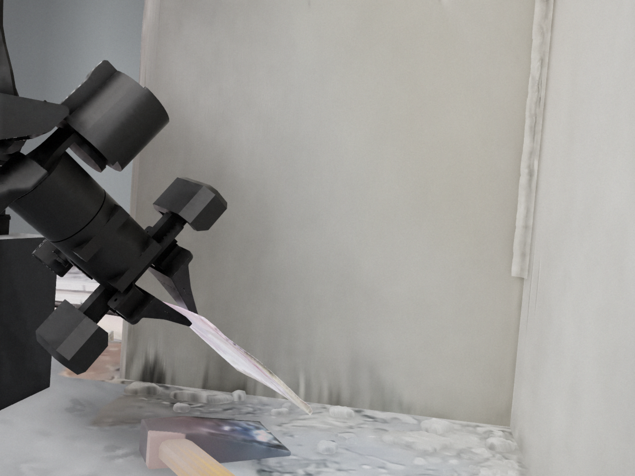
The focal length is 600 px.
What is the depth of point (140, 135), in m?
0.460
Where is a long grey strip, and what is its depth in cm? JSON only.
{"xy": [531, 117], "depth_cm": 70.8}
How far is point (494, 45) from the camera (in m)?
0.714
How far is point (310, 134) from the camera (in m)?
0.748
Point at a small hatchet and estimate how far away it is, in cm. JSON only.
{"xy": [186, 454], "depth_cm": 51.6}
